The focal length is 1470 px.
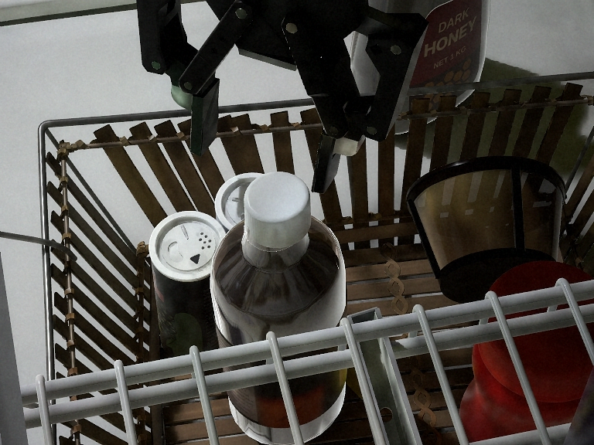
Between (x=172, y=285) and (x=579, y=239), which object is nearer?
(x=172, y=285)

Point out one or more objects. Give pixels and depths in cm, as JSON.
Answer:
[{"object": "basket", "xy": [206, 204], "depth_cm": 83.5}]

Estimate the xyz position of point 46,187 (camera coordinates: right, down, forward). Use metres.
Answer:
(-0.132, -0.019, 0.775)

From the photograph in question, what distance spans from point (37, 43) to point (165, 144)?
7.83 inches

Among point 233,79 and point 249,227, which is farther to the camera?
point 233,79

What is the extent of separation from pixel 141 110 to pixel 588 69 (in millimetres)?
290

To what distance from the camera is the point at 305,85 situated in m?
0.69

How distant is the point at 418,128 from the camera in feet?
2.71

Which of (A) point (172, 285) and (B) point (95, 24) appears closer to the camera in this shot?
(A) point (172, 285)

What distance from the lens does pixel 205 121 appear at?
739mm

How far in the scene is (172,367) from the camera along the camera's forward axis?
1.563 feet

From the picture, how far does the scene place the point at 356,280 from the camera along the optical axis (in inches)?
33.38

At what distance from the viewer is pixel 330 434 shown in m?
0.79

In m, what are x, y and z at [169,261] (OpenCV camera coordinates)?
(-0.065, 0.020, 0.749)

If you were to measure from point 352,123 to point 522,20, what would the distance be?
0.32 m

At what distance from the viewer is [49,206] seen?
2.925 ft

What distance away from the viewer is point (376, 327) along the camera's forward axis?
48.6 centimetres

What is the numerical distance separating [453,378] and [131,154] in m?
0.25
